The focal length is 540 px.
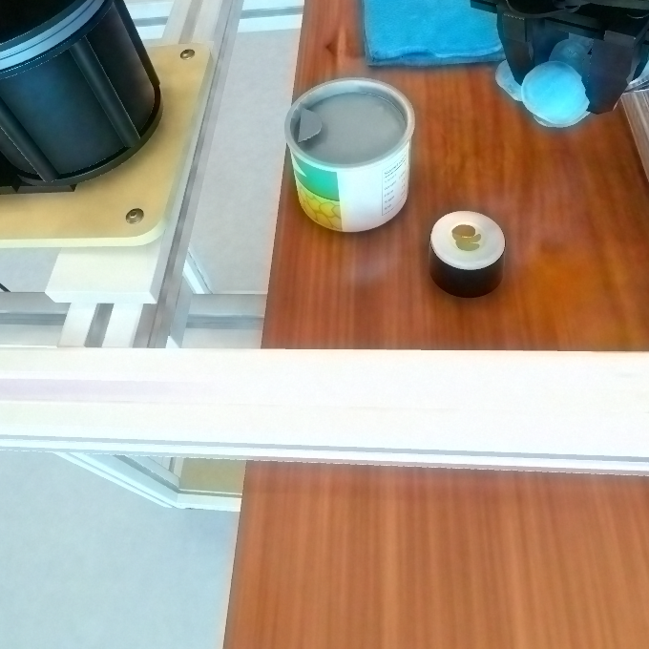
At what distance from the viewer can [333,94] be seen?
0.932ft

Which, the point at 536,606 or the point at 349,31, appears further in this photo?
the point at 349,31

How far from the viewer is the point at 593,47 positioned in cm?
21.0

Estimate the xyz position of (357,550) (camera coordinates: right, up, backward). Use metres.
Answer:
(0.012, -0.090, -0.232)

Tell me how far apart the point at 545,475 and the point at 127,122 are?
0.241 metres

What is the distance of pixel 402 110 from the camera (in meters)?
0.271

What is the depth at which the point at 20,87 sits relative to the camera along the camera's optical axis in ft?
0.669

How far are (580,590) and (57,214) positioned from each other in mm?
272

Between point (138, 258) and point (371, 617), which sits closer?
point (371, 617)

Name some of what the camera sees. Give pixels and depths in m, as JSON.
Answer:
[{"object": "small short cylinder", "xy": [478, 248], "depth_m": 0.256}, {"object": "round can", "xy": [368, 197], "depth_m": 0.274}]

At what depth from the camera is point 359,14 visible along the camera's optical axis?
0.388 m

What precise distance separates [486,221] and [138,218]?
0.165 meters

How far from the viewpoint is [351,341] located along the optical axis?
27.2 centimetres

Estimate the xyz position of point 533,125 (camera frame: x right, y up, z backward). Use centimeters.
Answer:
(12.5, 12.1, -32.4)

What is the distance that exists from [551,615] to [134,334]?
0.650ft

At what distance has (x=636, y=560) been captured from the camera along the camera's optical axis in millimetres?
223

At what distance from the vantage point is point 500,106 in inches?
13.10

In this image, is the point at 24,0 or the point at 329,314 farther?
the point at 329,314
